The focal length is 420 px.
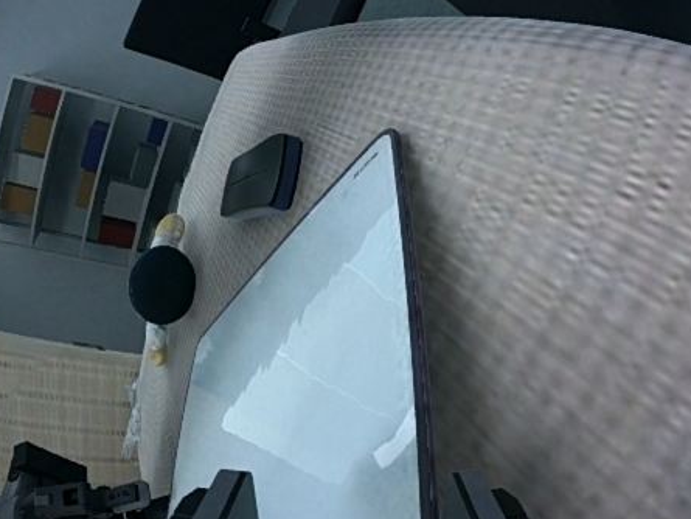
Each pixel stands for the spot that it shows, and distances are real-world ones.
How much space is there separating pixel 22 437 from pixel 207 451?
65.0 cm

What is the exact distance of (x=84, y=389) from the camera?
64.5 cm

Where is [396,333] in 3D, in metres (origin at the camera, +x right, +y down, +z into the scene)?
(0.017, 0.024, 0.133)

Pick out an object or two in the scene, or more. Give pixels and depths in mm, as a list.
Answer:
- doll (149, 292): 401 mm
- black block (269, 170): 282 mm

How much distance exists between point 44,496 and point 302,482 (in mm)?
273

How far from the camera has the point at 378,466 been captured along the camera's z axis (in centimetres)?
11.3

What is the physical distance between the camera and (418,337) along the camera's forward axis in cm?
12.2

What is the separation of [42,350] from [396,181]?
72.8cm

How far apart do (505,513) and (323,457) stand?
3.22 inches

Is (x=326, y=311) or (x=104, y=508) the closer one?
(x=326, y=311)

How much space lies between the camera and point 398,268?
0.482ft

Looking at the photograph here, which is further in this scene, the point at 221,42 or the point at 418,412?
the point at 221,42

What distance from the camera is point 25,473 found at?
0.30 m

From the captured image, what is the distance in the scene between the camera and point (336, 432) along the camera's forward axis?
13.8 centimetres

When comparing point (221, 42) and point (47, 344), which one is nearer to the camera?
point (47, 344)

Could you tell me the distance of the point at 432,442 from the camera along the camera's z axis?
10.3 cm

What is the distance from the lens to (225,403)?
0.25 metres

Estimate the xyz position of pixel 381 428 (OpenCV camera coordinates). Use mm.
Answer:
(11, 51, 120)
